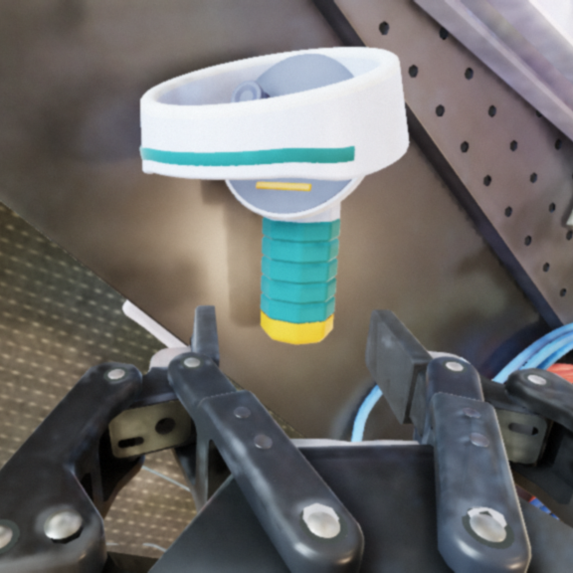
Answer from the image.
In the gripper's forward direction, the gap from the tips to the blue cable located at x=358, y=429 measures 64 mm.
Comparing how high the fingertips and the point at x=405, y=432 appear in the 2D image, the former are higher.
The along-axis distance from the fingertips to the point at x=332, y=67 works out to 48 mm.
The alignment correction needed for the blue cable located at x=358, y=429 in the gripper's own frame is 53 mm to the right and 94 mm down.
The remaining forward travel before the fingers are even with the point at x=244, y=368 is 55 mm.
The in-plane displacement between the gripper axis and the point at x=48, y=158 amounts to 92 mm to the left and 55 mm up.
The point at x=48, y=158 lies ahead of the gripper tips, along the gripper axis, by 44 mm.
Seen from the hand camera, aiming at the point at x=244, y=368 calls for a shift down.
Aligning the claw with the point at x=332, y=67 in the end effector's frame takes 20 mm to the right and 88 mm up.
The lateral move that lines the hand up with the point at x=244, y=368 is 12 mm to the left.
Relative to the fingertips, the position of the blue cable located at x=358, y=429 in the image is lower.
